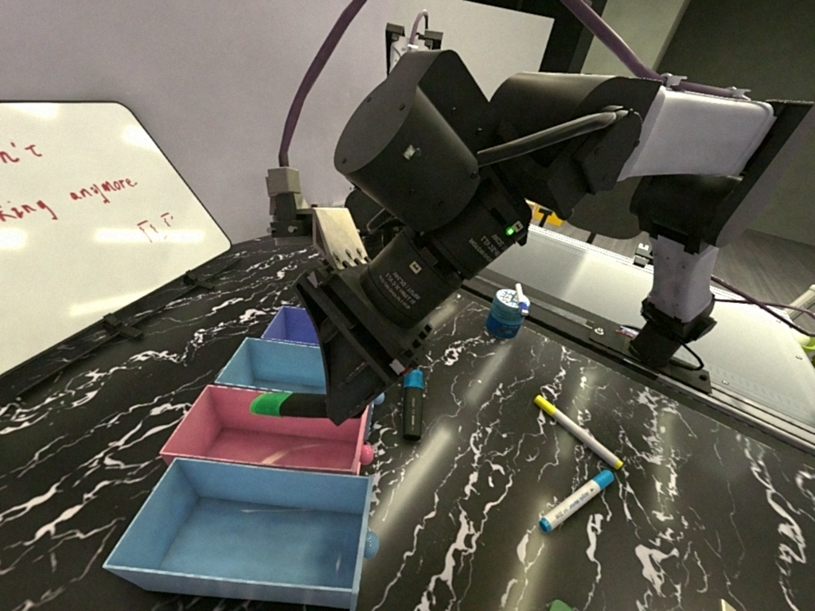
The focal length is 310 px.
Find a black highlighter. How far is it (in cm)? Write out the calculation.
Position in the image: (415, 416)
Edges: (411, 440), (413, 386)
Apparent span = sqrt((413 - 411)^2 + (440 - 386)^2) = 54 px
Actual span ≈ 7.4 cm
Depth = focal length * actual span / apparent span = 310 * 7.4 / 54 = 42.5 cm
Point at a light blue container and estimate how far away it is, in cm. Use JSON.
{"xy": [175, 544], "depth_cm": 26.9}
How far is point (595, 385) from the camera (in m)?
0.51
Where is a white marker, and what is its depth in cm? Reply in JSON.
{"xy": [586, 441], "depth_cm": 40.7}
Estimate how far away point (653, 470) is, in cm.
39.5
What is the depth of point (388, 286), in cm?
20.4
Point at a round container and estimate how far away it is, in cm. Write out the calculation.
Position in the image: (512, 324)
Edges: (487, 318), (518, 329)
Apparent span = sqrt((518 - 487)^2 + (329 - 318)^2) = 33 px
Actual span ≈ 6.0 cm
Depth = focal length * actual span / apparent span = 310 * 6.0 / 33 = 56.4 cm
